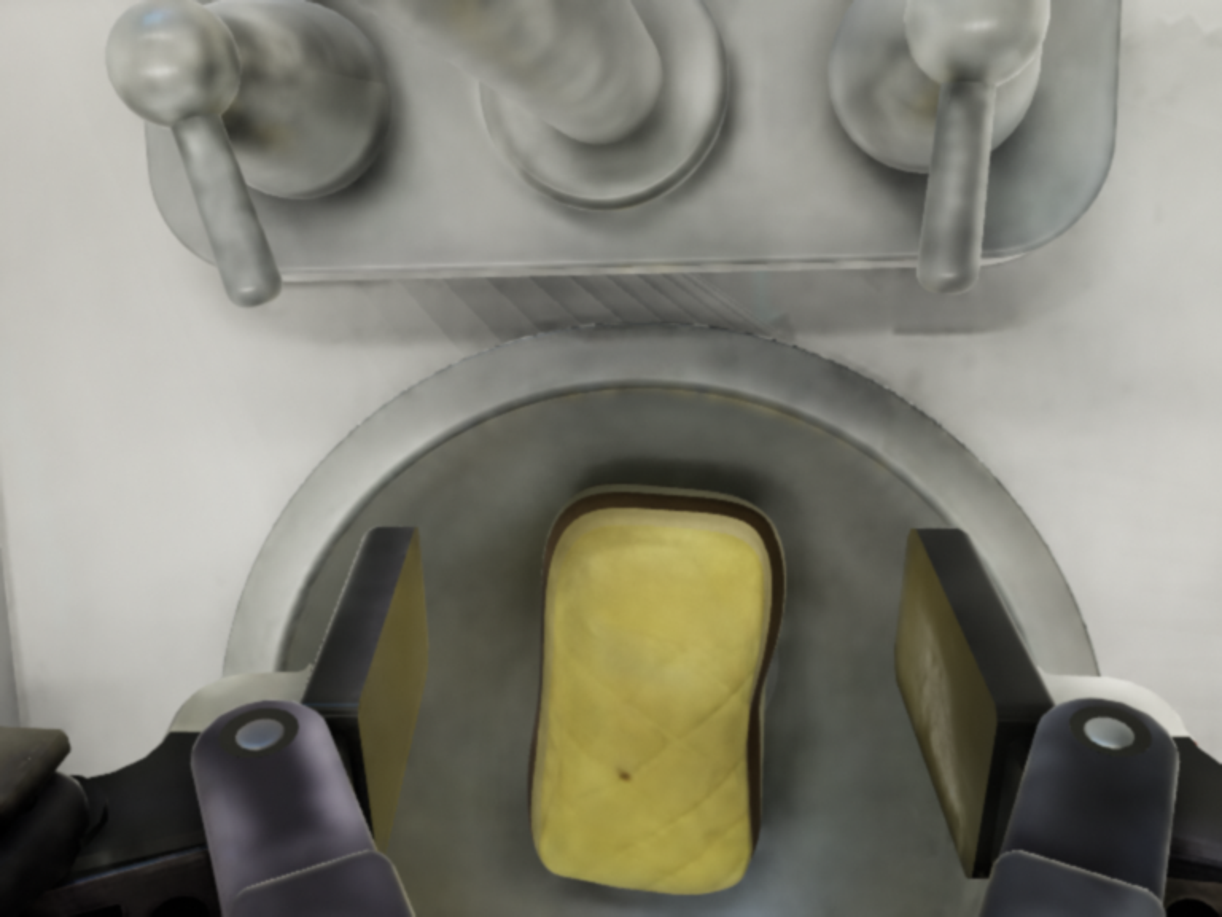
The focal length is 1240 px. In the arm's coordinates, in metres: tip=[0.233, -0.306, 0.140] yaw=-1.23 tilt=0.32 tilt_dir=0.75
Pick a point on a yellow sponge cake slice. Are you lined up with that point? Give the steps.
Yellow sponge cake slice: at (673, 734)
Where the gripper would land: (707, 449)
Gap right in the picture ≈ -0.004 m
Gap up in the picture ≈ -0.052 m
Picture right, in the arm's axes = (cos(yaw), sin(yaw)) = (cos(-1.23), sin(-1.23)) = (0.334, -0.942)
Picture up, in the arm's axes = (-sin(yaw), cos(yaw)) = (0.942, 0.334)
Move = gap right * picture right + gap up * picture up = -0.004 * (0.334, -0.942) + (-0.052) * (0.942, 0.334) = (-0.050, -0.014) m
New position = tip + move = (0.233, -0.306) + (-0.050, -0.014) = (0.183, -0.320) m
Distance to move = sqrt((-0.050)^2 + (-0.014)^2) = 0.052 m
Lined up (within 0.02 m)? 0.052 >= 0.02, so no
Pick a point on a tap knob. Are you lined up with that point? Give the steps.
Tap knob: at (914, 96)
Where the gripper would land: (707, 449)
Gap right in the picture ≈ 0.030 m
Gap up in the picture ≈ 0.061 m
Picture right, in the arm's axes = (cos(yaw), sin(yaw)) = (cos(-1.23), sin(-1.23)) = (0.334, -0.942)
Picture up, in the arm's axes = (-sin(yaw), cos(yaw)) = (0.942, 0.334)
Move = gap right * picture right + gap up * picture up = 0.030 * (0.334, -0.942) + 0.061 * (0.942, 0.334) = (0.067, -0.008) m
New position = tip + move = (0.233, -0.306) + (0.067, -0.008) = (0.300, -0.314) m
Distance to move = sqrt(0.067^2 + (-0.008)^2) = 0.067 m
Lined up (within 0.02 m)? 0.067 >= 0.02, so no
